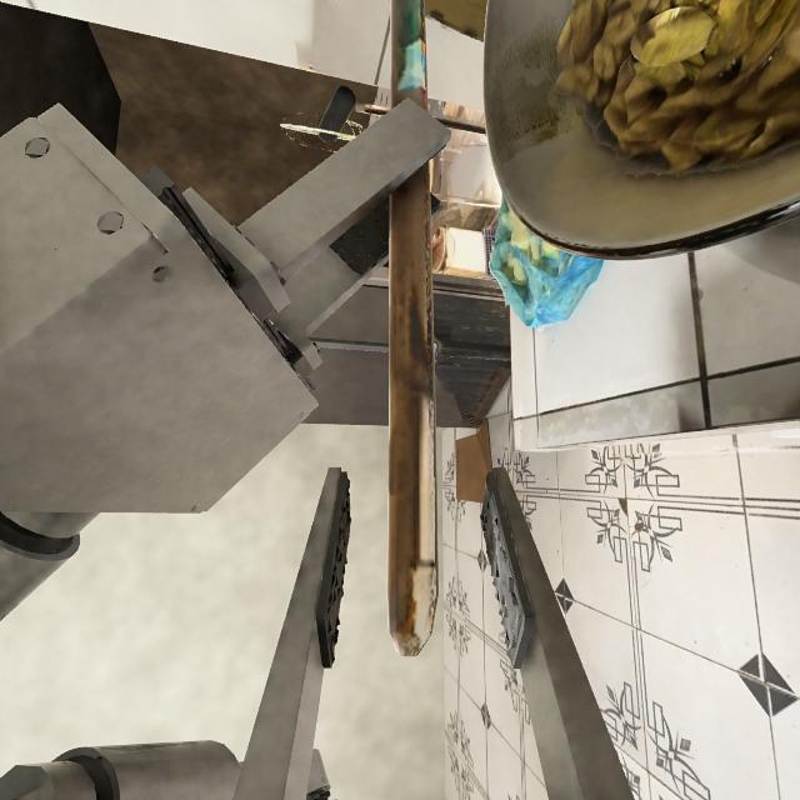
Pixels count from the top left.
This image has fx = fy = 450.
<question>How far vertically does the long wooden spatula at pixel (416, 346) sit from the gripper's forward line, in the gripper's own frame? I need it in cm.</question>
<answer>4.0 centimetres up</answer>
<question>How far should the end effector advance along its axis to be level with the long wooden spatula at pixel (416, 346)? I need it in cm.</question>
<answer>3.3 centimetres</answer>
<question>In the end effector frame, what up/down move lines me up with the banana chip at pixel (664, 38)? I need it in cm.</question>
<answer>15.7 centimetres up</answer>
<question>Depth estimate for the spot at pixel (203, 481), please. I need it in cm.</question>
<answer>20.5 centimetres</answer>
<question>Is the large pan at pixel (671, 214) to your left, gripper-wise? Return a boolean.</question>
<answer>False</answer>
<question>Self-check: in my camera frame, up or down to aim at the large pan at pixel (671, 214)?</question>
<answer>Up</answer>
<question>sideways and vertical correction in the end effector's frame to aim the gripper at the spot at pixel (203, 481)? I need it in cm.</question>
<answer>9.5 centimetres to the left, 3.2 centimetres down</answer>
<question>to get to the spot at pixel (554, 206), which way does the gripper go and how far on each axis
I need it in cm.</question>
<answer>11.8 centimetres to the right, 5.2 centimetres up, 27.6 centimetres forward</answer>
